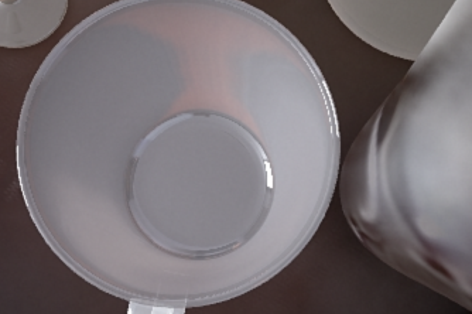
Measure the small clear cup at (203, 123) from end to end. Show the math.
Real size ~ 7.1 cm
Opposite edges: (62, 260), (295, 36)
Size in the image = sqrt((295 - 62)**2 + (260 - 36)**2) = 323 px
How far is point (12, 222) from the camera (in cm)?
20.4
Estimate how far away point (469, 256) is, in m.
0.070
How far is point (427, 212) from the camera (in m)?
0.084
